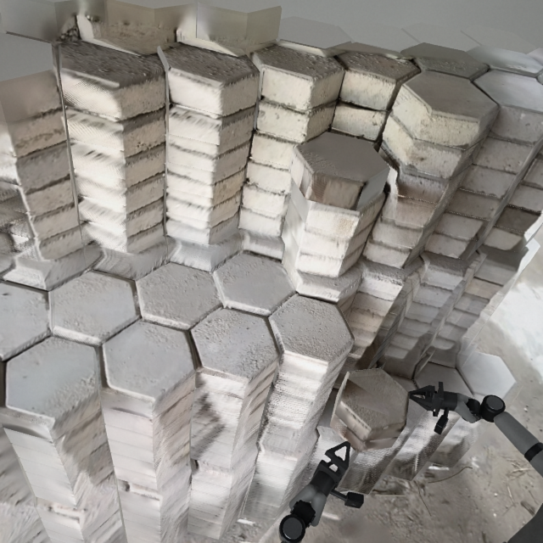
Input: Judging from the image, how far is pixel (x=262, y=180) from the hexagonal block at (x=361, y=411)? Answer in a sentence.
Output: It comes to 716 millimeters.
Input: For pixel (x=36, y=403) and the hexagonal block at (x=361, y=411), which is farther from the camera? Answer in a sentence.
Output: The hexagonal block at (x=361, y=411) is deeper.
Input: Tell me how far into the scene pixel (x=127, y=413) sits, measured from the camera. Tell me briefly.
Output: 1075 millimeters, roughly.
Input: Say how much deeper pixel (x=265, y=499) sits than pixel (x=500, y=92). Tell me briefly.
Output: By about 530 millimeters.
